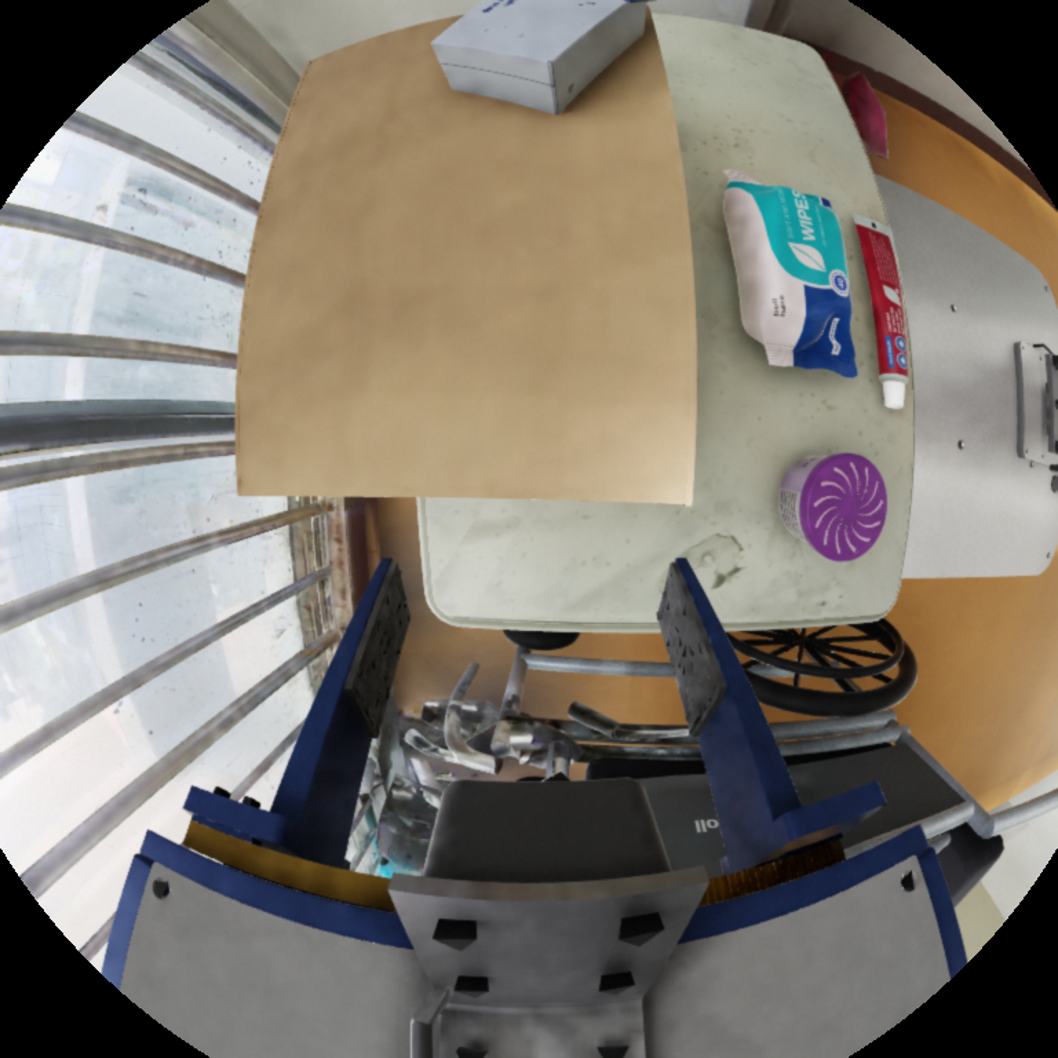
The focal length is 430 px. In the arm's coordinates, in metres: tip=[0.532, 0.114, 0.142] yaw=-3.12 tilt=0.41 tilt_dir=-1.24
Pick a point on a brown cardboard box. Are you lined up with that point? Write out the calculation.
Brown cardboard box: pixel (507, 358)
Where the gripper would land: (558, 524)
Offset right in the image ≈ -0.012 m
Offset up in the image ≈ 0.079 m
Image right, in the arm's axes = (cos(yaw), sin(yaw)) = (cos(-3.12), sin(-3.12)) = (-1.000, -0.022)
Image up, in the arm's axes = (-sin(yaw), cos(yaw)) = (0.022, -1.000)
Move = offset right * image right + offset up * image up = -0.012 * (-1.000, -0.022) + 0.079 * (0.022, -1.000) = (0.014, -0.079) m
New position = tip + move = (0.532, 0.114) + (0.014, -0.079) = (0.546, 0.035) m
Length of the move = sqrt(0.014^2 + (-0.079)^2) = 0.080 m
Lined up (within 0.02 m)? 0.080 >= 0.02, so no
